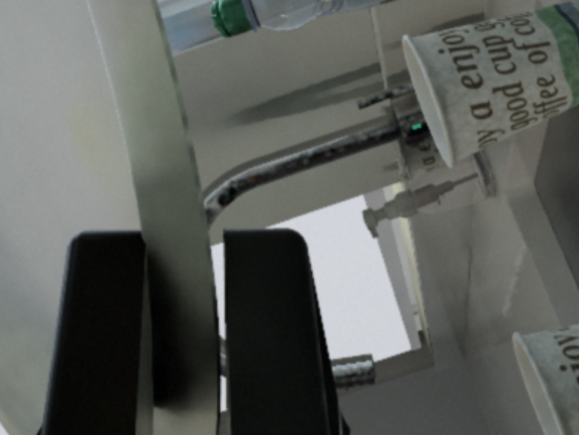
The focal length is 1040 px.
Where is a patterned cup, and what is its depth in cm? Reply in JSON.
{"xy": [542, 63], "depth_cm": 61.9}
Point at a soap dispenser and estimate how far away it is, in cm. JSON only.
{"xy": [426, 192], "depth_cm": 133.9}
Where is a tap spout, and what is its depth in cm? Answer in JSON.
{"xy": [307, 151], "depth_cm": 104.3}
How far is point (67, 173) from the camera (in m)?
0.143
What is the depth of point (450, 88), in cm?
61.8
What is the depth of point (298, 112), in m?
1.144
